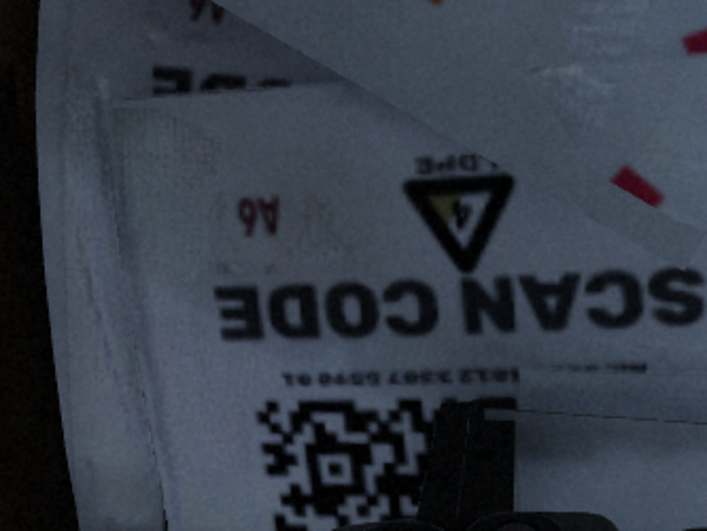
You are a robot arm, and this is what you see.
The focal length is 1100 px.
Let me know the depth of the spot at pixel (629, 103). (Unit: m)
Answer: 0.147 m
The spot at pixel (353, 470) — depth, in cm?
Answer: 17.6 cm
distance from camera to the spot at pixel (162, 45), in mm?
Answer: 180 mm
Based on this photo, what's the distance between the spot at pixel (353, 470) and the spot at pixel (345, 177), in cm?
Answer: 4.7 cm
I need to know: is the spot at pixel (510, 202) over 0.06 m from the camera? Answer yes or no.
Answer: yes
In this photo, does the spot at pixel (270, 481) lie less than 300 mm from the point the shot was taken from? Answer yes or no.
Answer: yes
